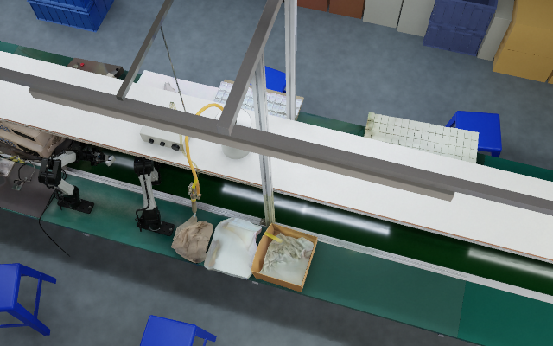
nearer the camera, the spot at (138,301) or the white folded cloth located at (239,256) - the white folded cloth located at (239,256)
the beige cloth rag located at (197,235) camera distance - 3.12 m
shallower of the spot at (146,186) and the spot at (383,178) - the spot at (383,178)
